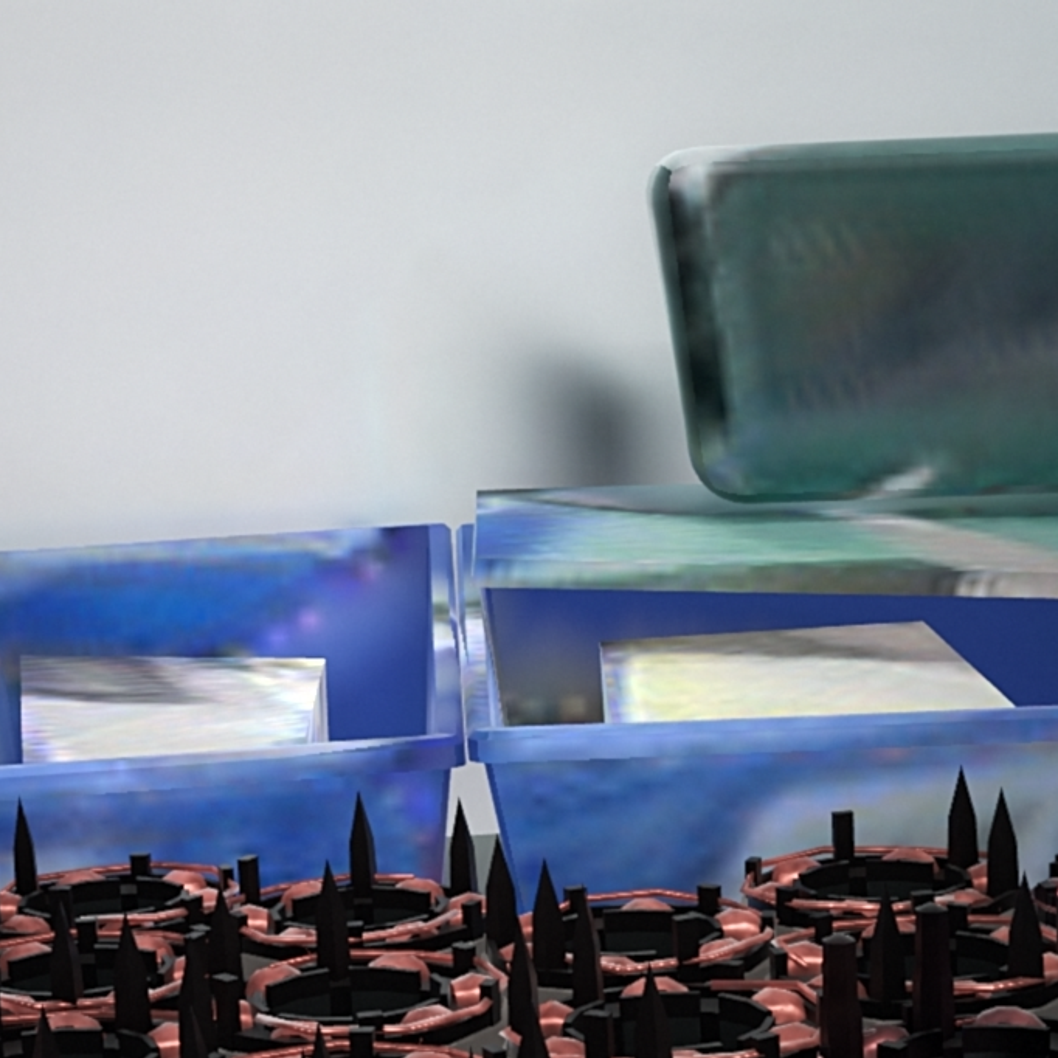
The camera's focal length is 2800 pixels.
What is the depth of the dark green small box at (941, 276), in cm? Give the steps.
True size ≈ 7.8 cm
Edge pixels: (936, 136), (951, 496)
Apparent size = √((951 - 936)² + (496 - 136)²) = 360 px
Distance = focal length · true size / apparent size = 2800 · 7.8 / 360 = 60.7 cm
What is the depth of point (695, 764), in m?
0.54
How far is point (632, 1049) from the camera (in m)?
0.42
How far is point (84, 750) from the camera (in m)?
0.59
